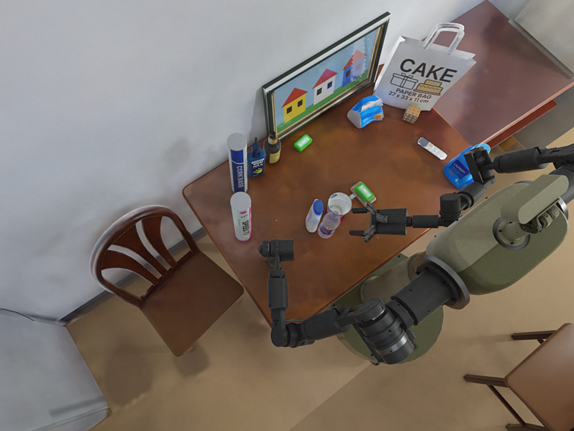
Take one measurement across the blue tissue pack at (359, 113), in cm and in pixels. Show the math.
True size ≈ 15.1 cm
Edge pixels: (348, 118), (380, 105)
Apparent size = √((380 - 348)² + (118 - 105)²) = 35 px
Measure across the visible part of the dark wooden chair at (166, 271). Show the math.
True size ≈ 41.9 cm
Edge pixels: (133, 305), (195, 242)
Apparent size = √((195 - 133)² + (305 - 242)²) = 88 px
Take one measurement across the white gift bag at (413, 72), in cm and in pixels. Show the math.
True size ≈ 46.4 cm
Edge pixels: (385, 103), (461, 24)
Apparent size = √((461 - 385)² + (103 - 24)²) = 110 px
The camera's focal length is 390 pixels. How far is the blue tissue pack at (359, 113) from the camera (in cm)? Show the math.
Depth = focal length × true size / apparent size = 390 × 15.1 / 35 = 168.3 cm
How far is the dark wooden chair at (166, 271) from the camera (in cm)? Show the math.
Depth = focal length × true size / apparent size = 390 × 41.9 / 88 = 185.7 cm
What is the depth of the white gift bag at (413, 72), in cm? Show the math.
Depth = focal length × true size / apparent size = 390 × 46.4 / 110 = 164.5 cm
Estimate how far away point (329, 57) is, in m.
1.57
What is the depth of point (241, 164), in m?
1.47
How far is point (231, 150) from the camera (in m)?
1.37
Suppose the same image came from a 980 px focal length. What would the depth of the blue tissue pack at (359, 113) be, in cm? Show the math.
Depth = focal length × true size / apparent size = 980 × 15.1 / 35 = 422.8 cm
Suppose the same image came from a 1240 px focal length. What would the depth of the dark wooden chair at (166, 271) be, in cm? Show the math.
Depth = focal length × true size / apparent size = 1240 × 41.9 / 88 = 590.4 cm
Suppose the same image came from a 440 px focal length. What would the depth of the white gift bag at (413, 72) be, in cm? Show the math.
Depth = focal length × true size / apparent size = 440 × 46.4 / 110 = 185.6 cm
